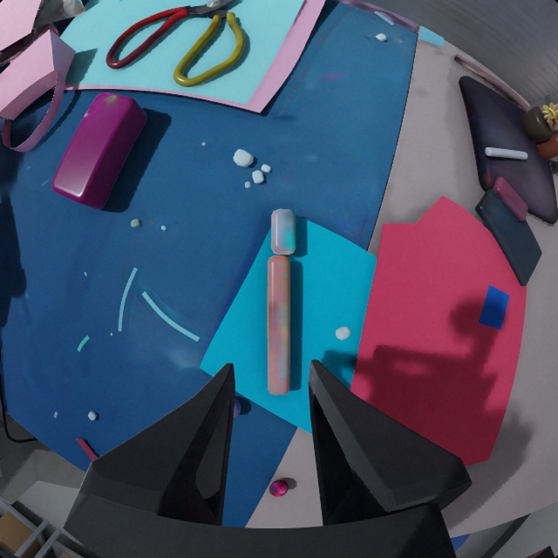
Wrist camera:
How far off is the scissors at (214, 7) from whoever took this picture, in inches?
6.4 inches.
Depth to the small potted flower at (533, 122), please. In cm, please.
15.5 centimetres, roughly.
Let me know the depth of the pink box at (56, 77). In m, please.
That's 0.147 metres.
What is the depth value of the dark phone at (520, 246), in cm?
Somewhere near 17.7 centimetres.
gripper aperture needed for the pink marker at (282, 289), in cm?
About 1.4 centimetres, judging by the image.
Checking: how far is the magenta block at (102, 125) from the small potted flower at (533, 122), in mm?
About 393 millimetres, straight-line.
